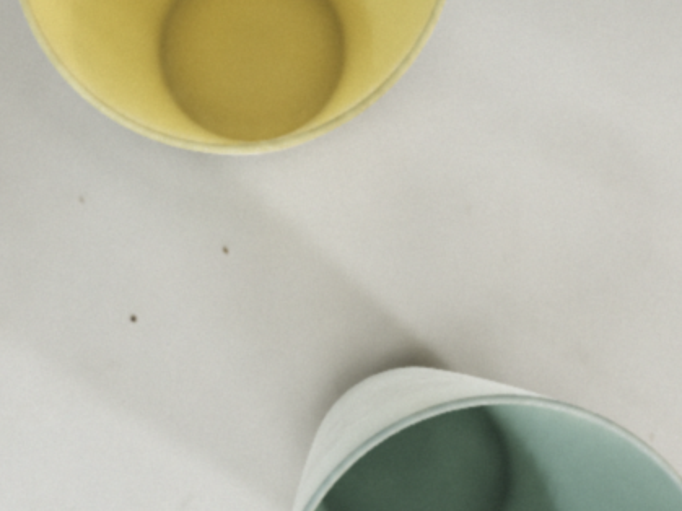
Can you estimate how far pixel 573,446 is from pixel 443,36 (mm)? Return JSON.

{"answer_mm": 112}

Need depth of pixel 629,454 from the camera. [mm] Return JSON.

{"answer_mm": 136}

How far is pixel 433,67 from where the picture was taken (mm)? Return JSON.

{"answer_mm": 206}

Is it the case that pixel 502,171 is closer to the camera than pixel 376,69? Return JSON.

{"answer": false}

